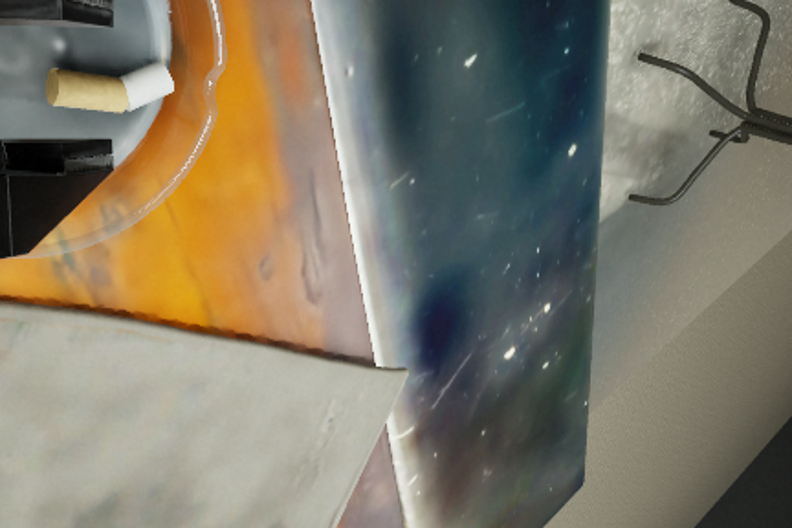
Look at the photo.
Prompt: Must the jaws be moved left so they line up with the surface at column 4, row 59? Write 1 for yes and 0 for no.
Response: 1

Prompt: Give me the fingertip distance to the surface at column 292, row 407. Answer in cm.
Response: approximately 21.5 centimetres

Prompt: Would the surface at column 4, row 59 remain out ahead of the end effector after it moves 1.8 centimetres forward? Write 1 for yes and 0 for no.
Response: 1

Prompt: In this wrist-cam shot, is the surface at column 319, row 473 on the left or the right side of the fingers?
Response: right

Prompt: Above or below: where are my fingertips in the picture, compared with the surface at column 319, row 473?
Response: above

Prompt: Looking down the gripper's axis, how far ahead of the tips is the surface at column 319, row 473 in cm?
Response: approximately 19.3 centimetres

